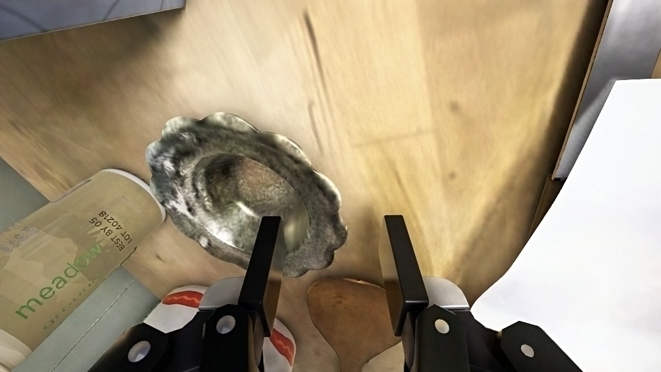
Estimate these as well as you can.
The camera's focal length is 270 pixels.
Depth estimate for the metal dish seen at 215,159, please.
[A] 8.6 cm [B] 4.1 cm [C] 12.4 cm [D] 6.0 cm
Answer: C
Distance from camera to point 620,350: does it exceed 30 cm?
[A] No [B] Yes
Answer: A
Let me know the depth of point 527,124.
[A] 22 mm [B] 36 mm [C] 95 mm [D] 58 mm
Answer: C
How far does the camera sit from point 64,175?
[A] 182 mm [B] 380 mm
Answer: A
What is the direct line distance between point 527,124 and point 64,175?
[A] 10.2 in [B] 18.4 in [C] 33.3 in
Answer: A
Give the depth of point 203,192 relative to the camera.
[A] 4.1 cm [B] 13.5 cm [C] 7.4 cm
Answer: B
